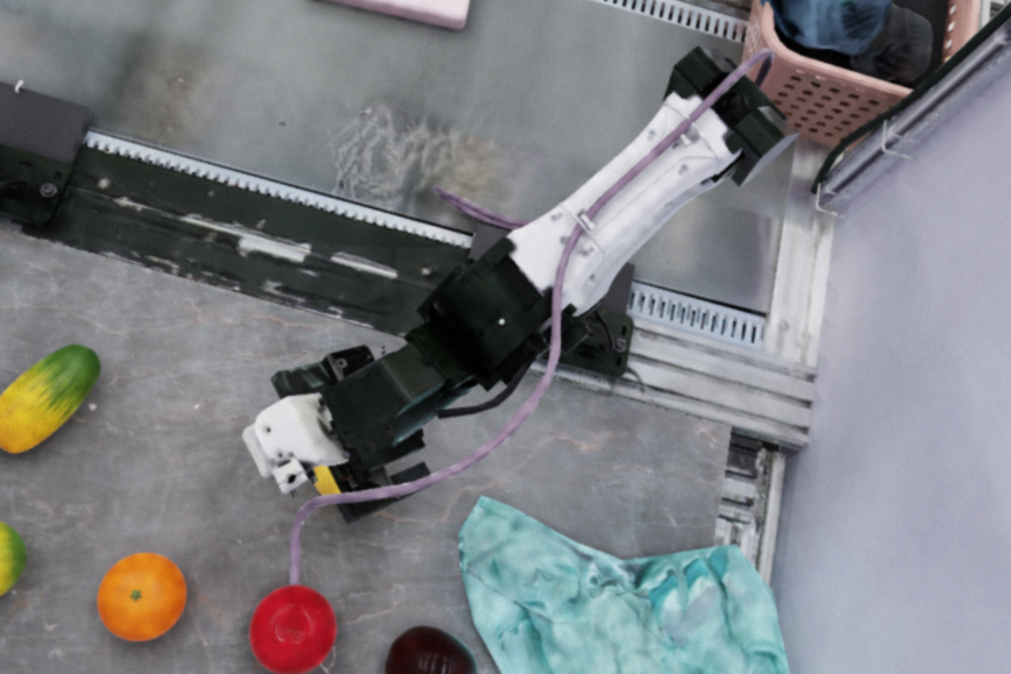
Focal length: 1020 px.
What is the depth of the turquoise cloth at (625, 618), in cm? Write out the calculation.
True span ≈ 29.3 cm
Edges: (472, 618), (778, 618)
Span in pixels = 778 - 472 = 306 px
Depth = focal length · true span / span in pixels = 1020 · 29.3 / 306 = 97.7 cm
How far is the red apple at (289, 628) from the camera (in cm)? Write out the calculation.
True span ≈ 7.8 cm
Edges: (261, 600), (322, 661)
Span in pixels = √((322 - 261)² + (661 - 600)²) = 86 px
Depth = focal length · true span / span in pixels = 1020 · 7.8 / 86 = 92.5 cm
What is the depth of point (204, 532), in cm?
98.3
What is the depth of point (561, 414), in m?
1.07
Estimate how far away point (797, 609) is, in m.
1.02
